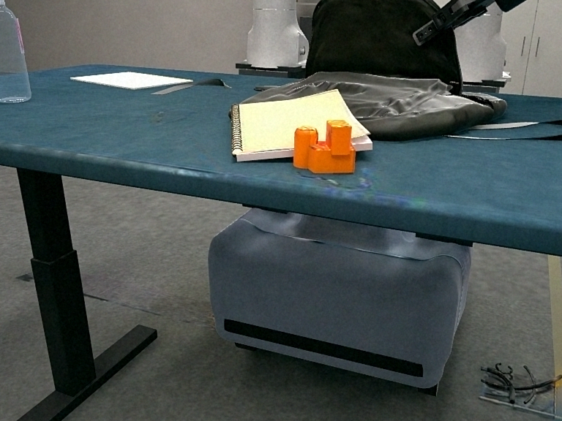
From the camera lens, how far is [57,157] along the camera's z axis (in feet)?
1.907

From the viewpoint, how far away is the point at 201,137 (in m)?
0.651

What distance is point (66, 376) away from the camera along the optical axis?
1.274 metres

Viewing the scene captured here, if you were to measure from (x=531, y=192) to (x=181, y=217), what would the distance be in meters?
2.113

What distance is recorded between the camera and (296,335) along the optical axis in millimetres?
1278

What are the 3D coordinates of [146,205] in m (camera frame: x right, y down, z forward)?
(-0.660, -0.023, 2.602)

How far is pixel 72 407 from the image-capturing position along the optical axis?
1286mm

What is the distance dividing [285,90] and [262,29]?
525 millimetres

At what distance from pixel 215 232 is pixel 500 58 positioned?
4.812 ft

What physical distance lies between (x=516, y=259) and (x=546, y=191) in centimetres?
172.8

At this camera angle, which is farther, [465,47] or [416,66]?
[465,47]

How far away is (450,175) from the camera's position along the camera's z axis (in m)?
0.511

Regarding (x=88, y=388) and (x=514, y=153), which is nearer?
(x=514, y=153)

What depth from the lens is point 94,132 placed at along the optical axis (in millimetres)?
668

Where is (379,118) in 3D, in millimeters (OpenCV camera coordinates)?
(123, -114, 644)

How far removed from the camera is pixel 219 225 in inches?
93.24

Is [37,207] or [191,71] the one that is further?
[191,71]
